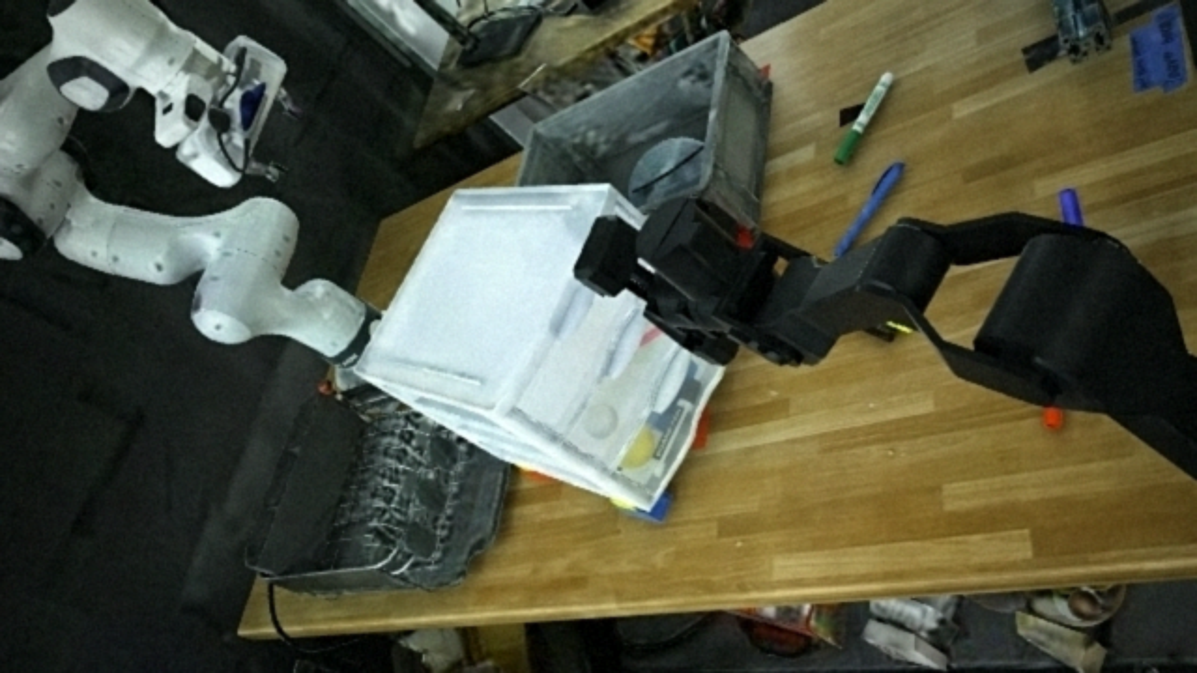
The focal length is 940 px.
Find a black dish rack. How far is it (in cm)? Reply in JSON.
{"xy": [440, 449], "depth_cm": 127.9}
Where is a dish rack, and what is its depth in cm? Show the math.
Position in the image: (305, 479)
Endpoints: (273, 474), (342, 497)
Apparent span = √((342 − 273)² + (497 − 474)²) = 73 px
Physical span ≈ 11.3 cm
Depth = focal length × physical span ÷ apparent span = 940 × 11.3 ÷ 73 = 145.5 cm
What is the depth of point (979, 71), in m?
1.142
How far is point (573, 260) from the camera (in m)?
0.965
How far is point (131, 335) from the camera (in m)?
1.665
